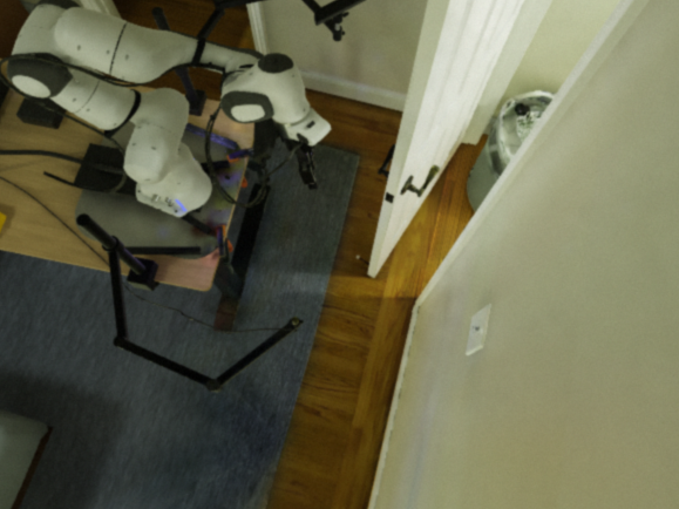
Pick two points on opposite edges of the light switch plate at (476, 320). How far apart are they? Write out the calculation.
Actual size ≈ 8.2 cm
Edge pixels: (474, 351), (482, 308)
Size in pixels = sqrt((482 - 474)^2 + (351 - 308)^2) = 44 px
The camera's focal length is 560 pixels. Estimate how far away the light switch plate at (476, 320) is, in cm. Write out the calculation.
Depth = focal length * actual size / size in pixels = 560 * 8.2 / 44 = 104.4 cm
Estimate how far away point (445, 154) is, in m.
2.27
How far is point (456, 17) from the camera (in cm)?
95.8
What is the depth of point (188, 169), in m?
1.51
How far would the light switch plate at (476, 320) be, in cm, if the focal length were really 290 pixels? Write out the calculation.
Depth = focal length * actual size / size in pixels = 290 * 8.2 / 44 = 54.0 cm
